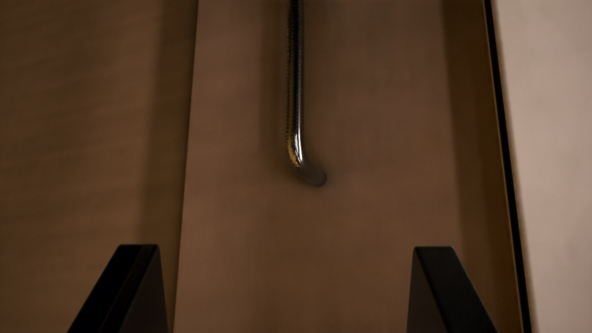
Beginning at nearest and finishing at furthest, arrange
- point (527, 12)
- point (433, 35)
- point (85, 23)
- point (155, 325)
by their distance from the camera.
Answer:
point (155, 325), point (527, 12), point (433, 35), point (85, 23)

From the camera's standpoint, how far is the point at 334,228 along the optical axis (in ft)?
0.792

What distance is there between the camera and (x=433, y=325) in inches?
3.31

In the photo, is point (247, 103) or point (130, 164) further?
point (130, 164)

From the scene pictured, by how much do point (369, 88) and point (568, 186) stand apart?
0.101 m

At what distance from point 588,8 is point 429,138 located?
76 mm

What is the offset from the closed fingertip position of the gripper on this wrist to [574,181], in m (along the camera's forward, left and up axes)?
(0.079, -0.095, 0.017)

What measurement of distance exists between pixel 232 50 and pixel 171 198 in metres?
0.086

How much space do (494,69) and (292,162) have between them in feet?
1.690

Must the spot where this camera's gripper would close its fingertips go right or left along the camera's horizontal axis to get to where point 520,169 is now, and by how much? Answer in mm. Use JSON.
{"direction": "right", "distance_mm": 81}

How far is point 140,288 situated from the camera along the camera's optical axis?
0.086 m

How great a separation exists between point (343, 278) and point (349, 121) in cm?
7.2

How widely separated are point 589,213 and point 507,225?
3.7cm

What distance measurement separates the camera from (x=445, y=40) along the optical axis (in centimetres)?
24.6

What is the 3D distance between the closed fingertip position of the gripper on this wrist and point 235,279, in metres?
0.155

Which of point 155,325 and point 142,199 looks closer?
point 155,325

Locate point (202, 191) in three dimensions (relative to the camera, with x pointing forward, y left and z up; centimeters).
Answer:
(27.7, 4.7, -1.3)

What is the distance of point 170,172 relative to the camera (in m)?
0.298

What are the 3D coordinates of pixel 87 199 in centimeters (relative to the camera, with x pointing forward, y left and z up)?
(31.8, 12.1, -1.9)

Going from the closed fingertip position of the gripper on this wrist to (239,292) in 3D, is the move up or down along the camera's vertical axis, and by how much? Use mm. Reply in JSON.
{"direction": "down", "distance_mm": 36}

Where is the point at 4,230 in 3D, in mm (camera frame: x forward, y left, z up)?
(338, 180, -40)

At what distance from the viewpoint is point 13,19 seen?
1.316ft

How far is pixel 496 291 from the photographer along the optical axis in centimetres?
20.7

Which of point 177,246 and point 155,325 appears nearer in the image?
point 155,325

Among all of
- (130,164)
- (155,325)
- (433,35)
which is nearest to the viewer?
(155,325)

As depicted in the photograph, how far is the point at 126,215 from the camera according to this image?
302 millimetres

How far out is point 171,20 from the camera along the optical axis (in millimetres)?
333
